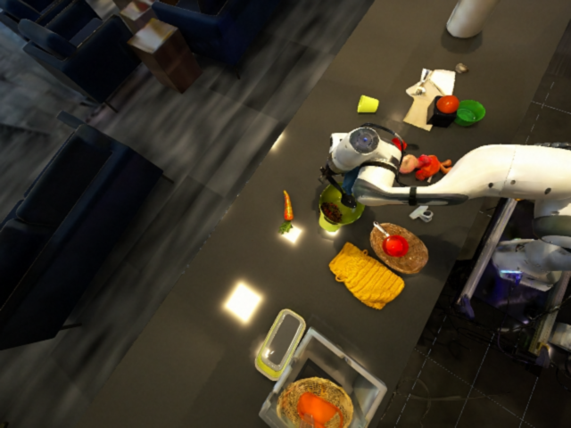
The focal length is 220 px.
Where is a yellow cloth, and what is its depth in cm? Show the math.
Pixel: (363, 283)
Opposite edges: (352, 293), (378, 261)
Size in pixels = √((378 − 352)² + (293 − 261)²) = 41 px
Real size ≈ 16.8 cm
Depth = focal length × real size ÷ size in pixels = 220 × 16.8 ÷ 41 = 90.1 cm
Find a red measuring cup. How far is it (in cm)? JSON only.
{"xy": [398, 242], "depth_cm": 89.9}
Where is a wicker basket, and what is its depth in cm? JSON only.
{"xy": [415, 267], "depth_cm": 84.3}
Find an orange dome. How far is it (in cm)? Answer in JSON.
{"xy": [442, 105], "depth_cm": 94.7}
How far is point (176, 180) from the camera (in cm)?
223.6
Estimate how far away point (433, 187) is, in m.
0.50
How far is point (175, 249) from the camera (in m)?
2.03
